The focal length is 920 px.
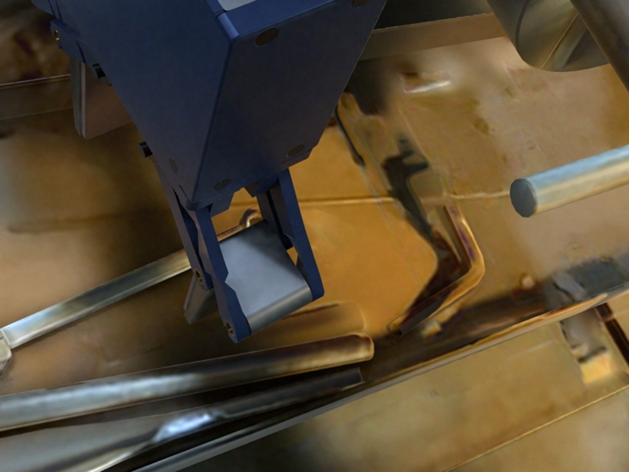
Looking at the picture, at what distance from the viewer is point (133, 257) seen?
40.6 cm

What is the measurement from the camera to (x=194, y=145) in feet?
0.705

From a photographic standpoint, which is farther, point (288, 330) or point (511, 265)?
point (511, 265)

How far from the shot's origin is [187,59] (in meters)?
0.194

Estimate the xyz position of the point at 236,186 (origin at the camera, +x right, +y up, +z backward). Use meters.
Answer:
(-0.021, 0.013, -0.244)

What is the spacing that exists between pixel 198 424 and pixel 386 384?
88mm

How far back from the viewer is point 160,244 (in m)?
0.413

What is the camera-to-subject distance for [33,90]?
0.406m

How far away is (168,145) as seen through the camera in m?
0.232

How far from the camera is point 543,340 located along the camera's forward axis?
533 mm

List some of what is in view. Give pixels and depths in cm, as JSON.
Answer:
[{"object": "combination wrench", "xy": [36, 329], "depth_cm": 36.8}, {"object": "hex key", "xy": [398, 326], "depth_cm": 42.9}, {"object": "long metal rod", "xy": [12, 417], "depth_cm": 34.3}, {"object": "silver cylindrical rod", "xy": [534, 187], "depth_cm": 24.7}]

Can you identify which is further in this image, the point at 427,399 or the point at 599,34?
the point at 427,399

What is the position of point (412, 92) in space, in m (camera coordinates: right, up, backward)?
(0.055, 0.081, -0.516)

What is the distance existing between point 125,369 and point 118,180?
0.297ft

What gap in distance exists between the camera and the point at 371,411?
1.544ft

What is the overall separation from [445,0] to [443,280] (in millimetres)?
184

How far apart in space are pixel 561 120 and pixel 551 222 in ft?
0.251

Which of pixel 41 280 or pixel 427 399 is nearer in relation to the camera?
pixel 41 280
